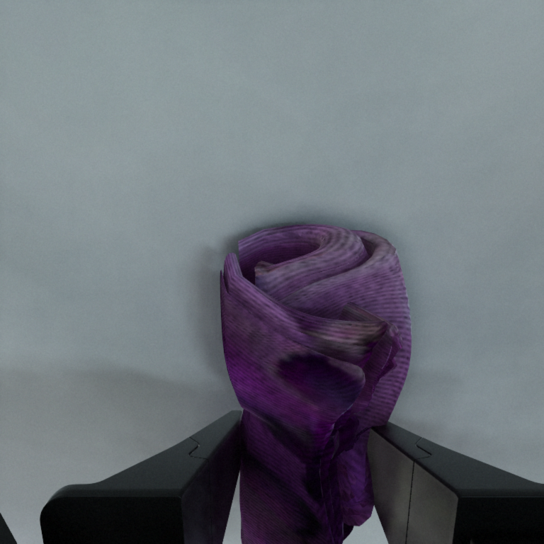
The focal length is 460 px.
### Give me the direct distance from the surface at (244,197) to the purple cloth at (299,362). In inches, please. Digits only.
1.9

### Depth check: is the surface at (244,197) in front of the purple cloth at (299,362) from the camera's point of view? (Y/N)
N

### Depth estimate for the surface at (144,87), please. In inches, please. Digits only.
4.1

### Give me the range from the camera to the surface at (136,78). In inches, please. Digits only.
4.1

